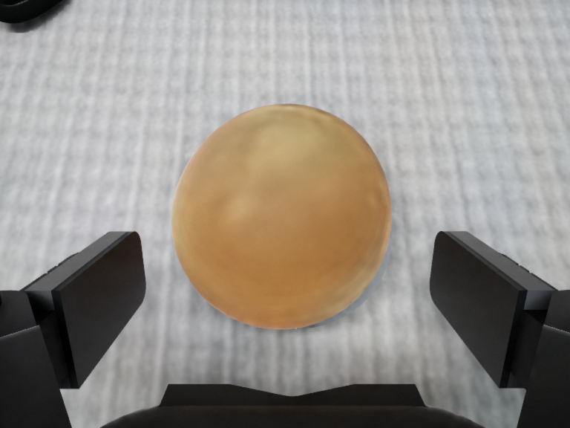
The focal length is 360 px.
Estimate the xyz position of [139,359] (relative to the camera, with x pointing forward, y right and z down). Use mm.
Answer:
(122, -50, 50)

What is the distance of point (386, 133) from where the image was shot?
0.150 metres

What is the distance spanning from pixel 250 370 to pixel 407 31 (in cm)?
16.1

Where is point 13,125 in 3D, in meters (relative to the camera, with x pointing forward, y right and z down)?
(0.153, -0.116, -0.038)

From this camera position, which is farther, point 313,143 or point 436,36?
point 436,36

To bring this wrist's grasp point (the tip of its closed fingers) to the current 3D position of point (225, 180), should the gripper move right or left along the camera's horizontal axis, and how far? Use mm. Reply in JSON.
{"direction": "left", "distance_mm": 17}

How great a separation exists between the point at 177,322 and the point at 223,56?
4.61 inches

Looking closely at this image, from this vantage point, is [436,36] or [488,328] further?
[436,36]

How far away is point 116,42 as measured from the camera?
0.547 ft

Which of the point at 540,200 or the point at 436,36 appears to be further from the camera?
the point at 436,36

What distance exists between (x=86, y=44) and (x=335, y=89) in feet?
0.387

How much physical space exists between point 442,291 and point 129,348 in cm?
10.3

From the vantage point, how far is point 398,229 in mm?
136

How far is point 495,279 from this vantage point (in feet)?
0.241

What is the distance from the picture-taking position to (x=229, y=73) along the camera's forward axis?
160mm

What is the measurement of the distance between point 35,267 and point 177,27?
12.1cm

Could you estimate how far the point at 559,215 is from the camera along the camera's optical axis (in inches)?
5.40

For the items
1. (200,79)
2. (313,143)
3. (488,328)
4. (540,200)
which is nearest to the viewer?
(488,328)

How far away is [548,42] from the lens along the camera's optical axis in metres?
0.164

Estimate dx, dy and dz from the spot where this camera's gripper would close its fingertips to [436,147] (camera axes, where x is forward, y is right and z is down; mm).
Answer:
(37, 61, -40)

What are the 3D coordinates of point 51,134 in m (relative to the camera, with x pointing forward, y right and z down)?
(0.151, -0.099, -0.034)

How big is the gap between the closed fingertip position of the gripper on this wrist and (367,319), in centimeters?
4.0

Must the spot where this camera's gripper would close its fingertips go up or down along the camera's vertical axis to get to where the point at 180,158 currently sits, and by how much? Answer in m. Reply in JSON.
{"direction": "up", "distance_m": 0.035}

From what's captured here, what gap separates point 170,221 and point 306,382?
0.251 feet

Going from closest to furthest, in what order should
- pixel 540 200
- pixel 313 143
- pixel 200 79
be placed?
pixel 313 143
pixel 540 200
pixel 200 79

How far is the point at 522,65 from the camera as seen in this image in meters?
0.160

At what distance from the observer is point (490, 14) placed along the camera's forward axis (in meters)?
0.169
